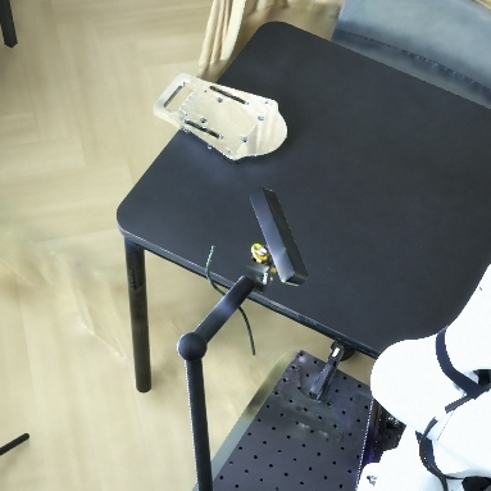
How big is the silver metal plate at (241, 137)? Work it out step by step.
Actual size ≈ 29.2 cm
Opposite edges: (155, 102), (285, 142)
Size in the image = sqrt((285 - 155)^2 + (142 - 102)^2) = 136 px
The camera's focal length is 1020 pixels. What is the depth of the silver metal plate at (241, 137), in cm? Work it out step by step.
Distance from the camera = focal length * actual size / size in the image = 1020 * 29.2 / 136 = 219.0 cm
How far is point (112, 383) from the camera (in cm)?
259.4
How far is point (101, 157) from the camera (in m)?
3.02
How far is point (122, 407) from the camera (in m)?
2.56
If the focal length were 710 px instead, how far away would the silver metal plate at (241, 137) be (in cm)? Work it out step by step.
Distance from the camera = focal length * actual size / size in the image = 710 * 29.2 / 136 = 152.4 cm
